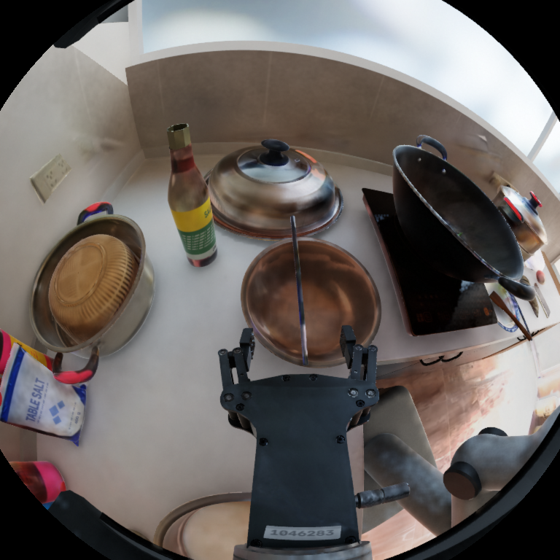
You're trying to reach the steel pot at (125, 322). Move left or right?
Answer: Left, no doubt.
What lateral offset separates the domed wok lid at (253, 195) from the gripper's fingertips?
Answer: Best guess: 7.3 cm to the left.
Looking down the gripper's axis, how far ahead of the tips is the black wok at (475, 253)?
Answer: Approximately 8.1 cm.
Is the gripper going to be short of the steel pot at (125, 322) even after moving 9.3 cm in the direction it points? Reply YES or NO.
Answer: NO
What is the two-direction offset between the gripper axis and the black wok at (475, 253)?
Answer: Shift 24.2 cm to the right and 5.3 cm up.
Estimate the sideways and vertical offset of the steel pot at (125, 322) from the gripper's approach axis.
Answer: The sideways and vertical offset from the gripper's axis to the steel pot at (125, 322) is 23.5 cm to the left and 5.3 cm down.
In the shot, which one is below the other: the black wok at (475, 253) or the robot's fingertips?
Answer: The robot's fingertips appear below the black wok at (475, 253) in the shot.
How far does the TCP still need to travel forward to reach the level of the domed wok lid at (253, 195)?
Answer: Roughly 29.7 cm ahead of the tips.
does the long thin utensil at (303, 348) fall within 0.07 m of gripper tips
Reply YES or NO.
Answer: NO
